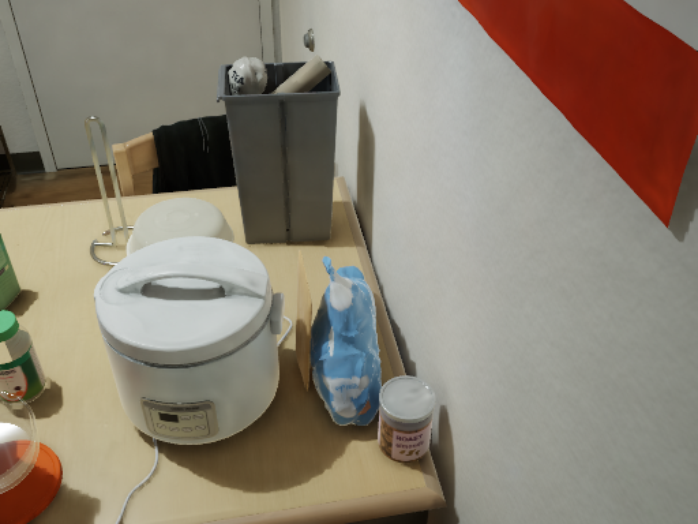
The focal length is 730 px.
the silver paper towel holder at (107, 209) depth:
149.5 cm
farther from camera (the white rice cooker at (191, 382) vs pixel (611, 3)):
the white rice cooker at (191, 382)
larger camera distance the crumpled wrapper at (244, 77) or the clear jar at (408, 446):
the crumpled wrapper
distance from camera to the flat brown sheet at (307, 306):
115.1 cm
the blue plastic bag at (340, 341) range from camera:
116.4 cm
